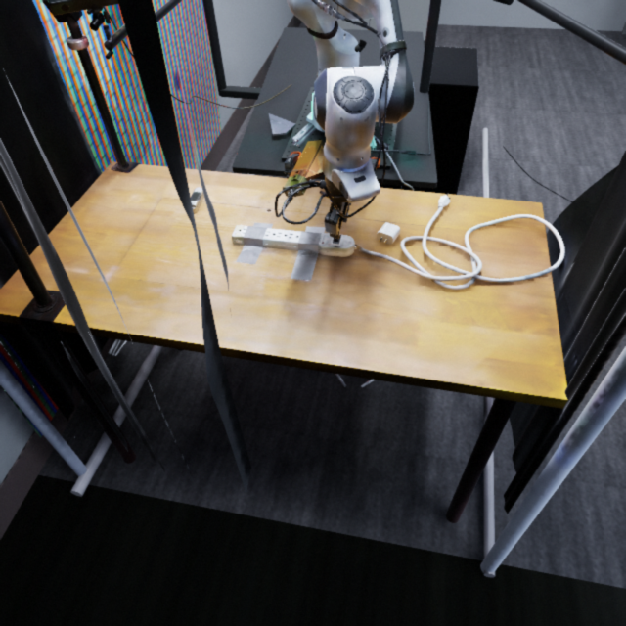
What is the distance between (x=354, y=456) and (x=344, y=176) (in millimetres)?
1018

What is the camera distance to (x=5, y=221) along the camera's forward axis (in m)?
0.934

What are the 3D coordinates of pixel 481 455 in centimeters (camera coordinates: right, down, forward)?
(39.2, 33.1, 119.0)

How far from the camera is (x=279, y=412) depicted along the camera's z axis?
5.824 ft

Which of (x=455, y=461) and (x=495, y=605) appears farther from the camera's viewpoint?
(x=455, y=461)

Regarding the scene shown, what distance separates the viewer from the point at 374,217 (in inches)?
50.34

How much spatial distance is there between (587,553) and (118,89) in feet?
6.676

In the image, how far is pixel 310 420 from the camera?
175.1cm

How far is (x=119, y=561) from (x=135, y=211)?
98.7 cm

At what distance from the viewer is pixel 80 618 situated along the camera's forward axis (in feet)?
4.491

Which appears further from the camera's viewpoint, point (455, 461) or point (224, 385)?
point (455, 461)

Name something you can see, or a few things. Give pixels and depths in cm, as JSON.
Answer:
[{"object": "white power strip", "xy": [326, 241], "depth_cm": 118.0}, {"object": "duct tape", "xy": [306, 270], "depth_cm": 115.7}, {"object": "white power cord", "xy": [442, 201], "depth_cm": 127.7}]

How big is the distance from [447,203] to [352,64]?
1.461 ft

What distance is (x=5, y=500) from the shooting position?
151.1cm

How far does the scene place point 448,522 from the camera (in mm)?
1507

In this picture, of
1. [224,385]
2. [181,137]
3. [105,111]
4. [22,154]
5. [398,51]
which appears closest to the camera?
[398,51]

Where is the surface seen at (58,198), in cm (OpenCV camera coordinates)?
(-67.2, -30.3, 135.0)

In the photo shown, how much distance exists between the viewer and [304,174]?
3.221 ft
